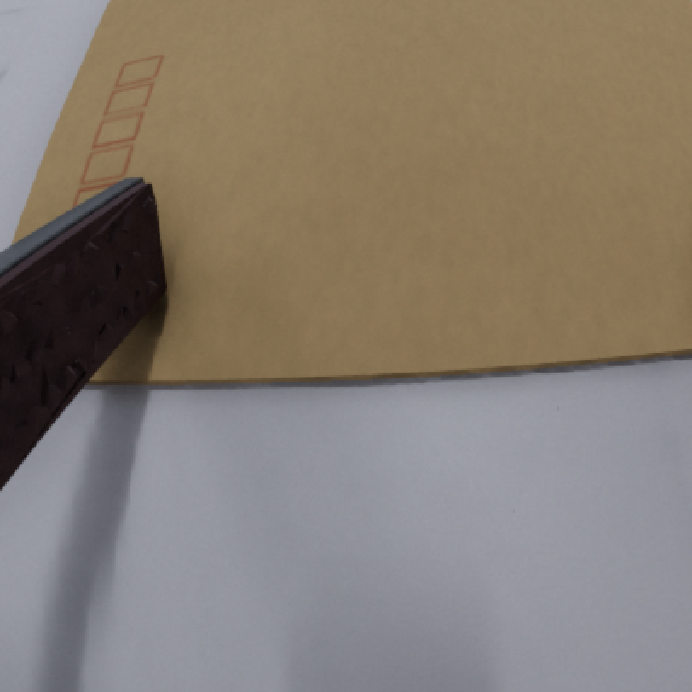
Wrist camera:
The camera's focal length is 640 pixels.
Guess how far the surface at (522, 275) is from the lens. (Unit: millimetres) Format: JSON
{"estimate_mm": 103}
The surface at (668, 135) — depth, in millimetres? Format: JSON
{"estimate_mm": 113}
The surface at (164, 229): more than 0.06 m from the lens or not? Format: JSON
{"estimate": true}
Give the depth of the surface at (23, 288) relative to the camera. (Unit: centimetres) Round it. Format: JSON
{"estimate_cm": 7}
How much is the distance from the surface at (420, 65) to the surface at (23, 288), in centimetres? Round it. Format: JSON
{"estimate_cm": 10}
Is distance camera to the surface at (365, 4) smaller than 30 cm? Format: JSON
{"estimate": true}
